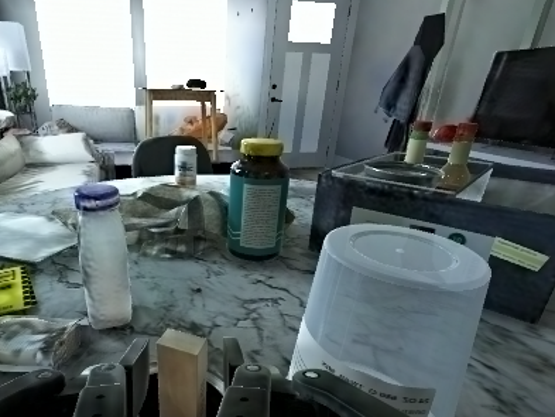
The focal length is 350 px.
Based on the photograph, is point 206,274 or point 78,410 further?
point 206,274

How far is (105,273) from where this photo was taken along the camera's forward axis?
28.4cm

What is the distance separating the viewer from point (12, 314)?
0.306 m

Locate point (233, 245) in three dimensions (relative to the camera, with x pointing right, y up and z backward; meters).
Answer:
(-0.072, -0.058, -0.491)

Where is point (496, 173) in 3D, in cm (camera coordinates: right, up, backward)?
(34.3, 4.6, -69.8)

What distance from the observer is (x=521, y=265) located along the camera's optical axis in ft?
1.388

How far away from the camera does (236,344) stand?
0.477 feet

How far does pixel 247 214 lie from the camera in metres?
0.469

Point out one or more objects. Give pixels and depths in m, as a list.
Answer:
- yellow packet [4, 282]: 0.351 m
- wooden block [182, 410]: 0.184 m
- blue capped bottle [112, 308]: 0.300 m
- crumpled cloth [144, 219]: 0.516 m

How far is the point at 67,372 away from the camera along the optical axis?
250mm

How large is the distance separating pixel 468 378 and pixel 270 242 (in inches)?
9.99

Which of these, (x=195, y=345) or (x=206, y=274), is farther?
(x=206, y=274)

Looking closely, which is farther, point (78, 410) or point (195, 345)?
point (195, 345)

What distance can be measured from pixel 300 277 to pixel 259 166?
15.3cm

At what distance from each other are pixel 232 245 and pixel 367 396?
404mm

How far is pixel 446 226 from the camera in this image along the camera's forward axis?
1.481 ft

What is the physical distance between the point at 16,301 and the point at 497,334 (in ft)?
1.656

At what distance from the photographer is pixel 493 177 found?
0.701 metres
